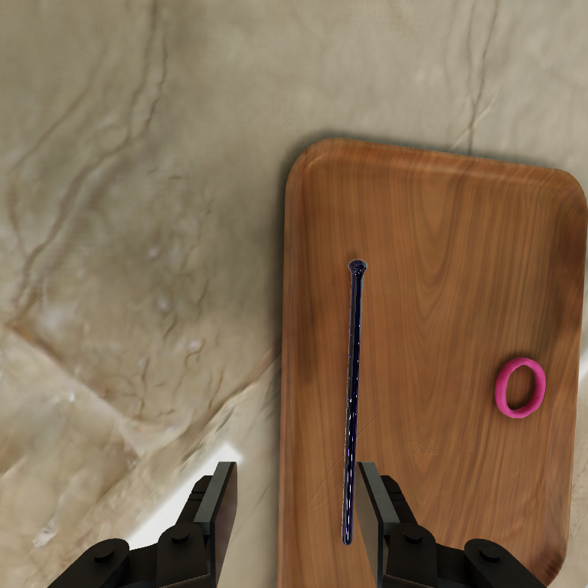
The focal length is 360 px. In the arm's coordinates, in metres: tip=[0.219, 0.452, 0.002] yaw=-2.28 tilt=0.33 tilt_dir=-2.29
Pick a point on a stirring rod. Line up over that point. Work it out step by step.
Stirring rod: pixel (347, 507)
Where the gripper would land: (263, 430)
Error right in the picture: about 0.045 m
Error up in the picture: about -0.046 m
Picture right, in the arm's axes = (cos(yaw), sin(yaw)) = (cos(-2.28), sin(-2.28)) = (-0.651, -0.759)
Picture up, in the arm's axes = (-sin(yaw), cos(yaw)) = (0.759, -0.651)
Move = error right * picture right + error up * picture up = 0.045 * (-0.651, -0.759) + (-0.046) * (0.759, -0.651) = (-0.064, -0.004) m
Target = tip + move = (0.219, 0.452) + (-0.064, -0.004) = (0.155, 0.448) m
Distance to move = sqrt((-0.064)^2 + (-0.004)^2) = 0.064 m
Lined up to begin with (within 0.02 m)? 0.064 >= 0.02, so no
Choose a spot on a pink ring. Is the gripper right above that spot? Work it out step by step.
Pink ring: pixel (533, 402)
Where the gripper would land: (263, 430)
Error right in the picture: about 0.185 m
Error up in the picture: about -0.004 m
Picture right, in the arm's axes = (cos(yaw), sin(yaw)) = (cos(-2.28), sin(-2.28)) = (-0.651, -0.759)
Picture up, in the arm's axes = (-sin(yaw), cos(yaw)) = (0.759, -0.651)
Move = error right * picture right + error up * picture up = 0.185 * (-0.651, -0.759) + (-0.004) * (0.759, -0.651) = (-0.123, -0.138) m
Target = tip + move = (0.219, 0.452) + (-0.123, -0.138) = (0.096, 0.314) m
Distance to move = sqrt((-0.123)^2 + (-0.138)^2) = 0.185 m
Lined up (within 0.02 m)? 0.185 >= 0.02, so no
